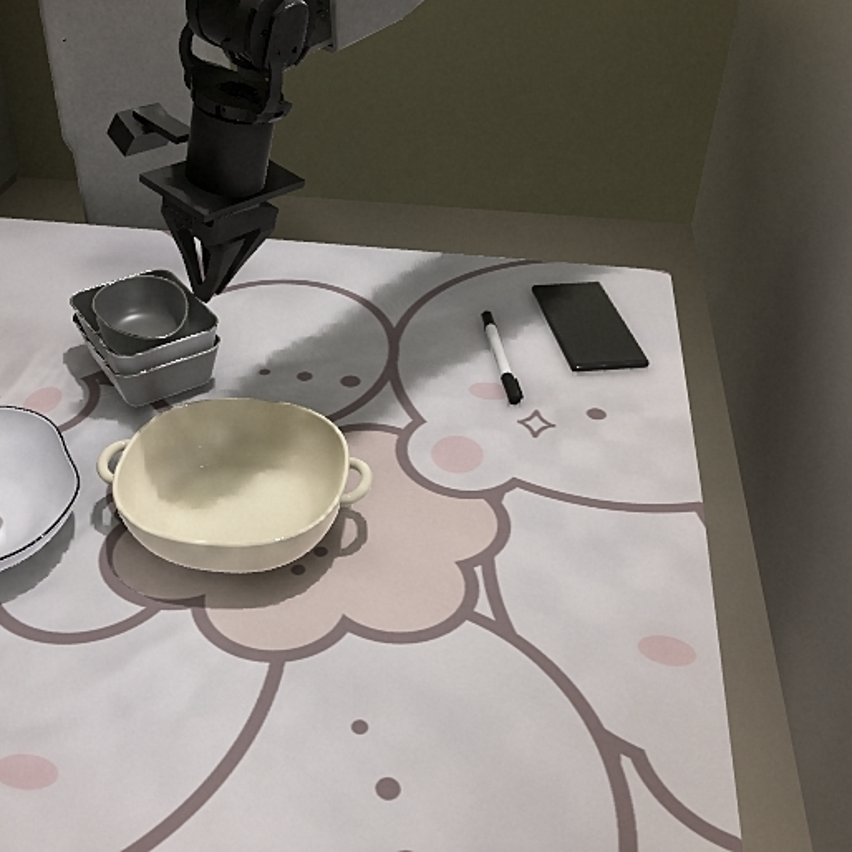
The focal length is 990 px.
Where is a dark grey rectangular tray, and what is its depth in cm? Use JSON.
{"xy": [154, 390], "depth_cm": 86.4}
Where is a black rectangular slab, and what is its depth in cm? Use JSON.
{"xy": [604, 335], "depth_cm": 93.0}
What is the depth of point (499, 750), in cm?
58.4
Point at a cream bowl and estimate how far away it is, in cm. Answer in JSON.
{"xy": [257, 508], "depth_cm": 75.7}
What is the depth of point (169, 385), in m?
0.87
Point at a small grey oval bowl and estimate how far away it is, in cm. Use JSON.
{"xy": [131, 307], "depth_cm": 94.3}
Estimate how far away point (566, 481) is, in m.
0.78
